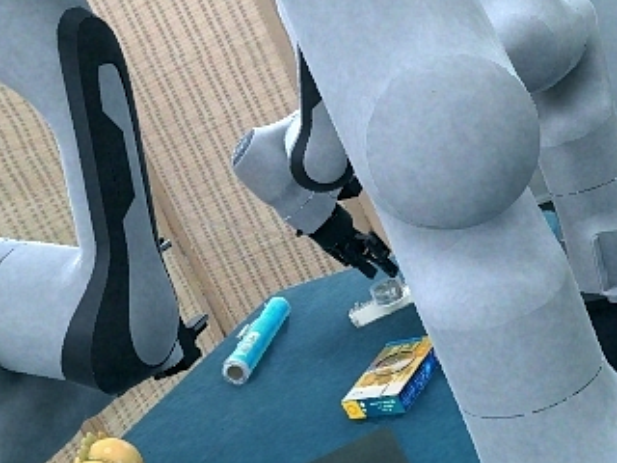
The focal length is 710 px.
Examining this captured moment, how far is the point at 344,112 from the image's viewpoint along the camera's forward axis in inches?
16.19

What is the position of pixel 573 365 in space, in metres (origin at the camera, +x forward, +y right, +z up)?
(0.462, 0.175, -0.088)

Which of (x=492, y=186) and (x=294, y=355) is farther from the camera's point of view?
(x=294, y=355)

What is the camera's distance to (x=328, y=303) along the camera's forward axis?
1.439 metres

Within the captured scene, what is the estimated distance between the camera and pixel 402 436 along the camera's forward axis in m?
0.809

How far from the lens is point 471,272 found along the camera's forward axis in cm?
47.3

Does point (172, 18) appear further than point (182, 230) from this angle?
No

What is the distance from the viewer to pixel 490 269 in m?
0.468

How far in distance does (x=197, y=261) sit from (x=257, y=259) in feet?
0.547

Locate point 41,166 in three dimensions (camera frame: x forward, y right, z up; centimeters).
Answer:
(161.2, -59.2, 14.3)

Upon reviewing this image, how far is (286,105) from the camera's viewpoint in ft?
5.659

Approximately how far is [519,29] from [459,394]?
1.531 feet

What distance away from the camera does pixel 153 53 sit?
1.776 metres

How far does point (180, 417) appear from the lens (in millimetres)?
1187

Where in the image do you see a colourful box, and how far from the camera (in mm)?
[402,392], 860 mm

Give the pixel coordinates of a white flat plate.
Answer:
(359, 317)

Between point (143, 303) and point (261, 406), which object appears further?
point (261, 406)

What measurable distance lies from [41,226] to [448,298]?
1.283 meters

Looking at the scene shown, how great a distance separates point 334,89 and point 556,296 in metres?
0.195

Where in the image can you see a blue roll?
(261,334)
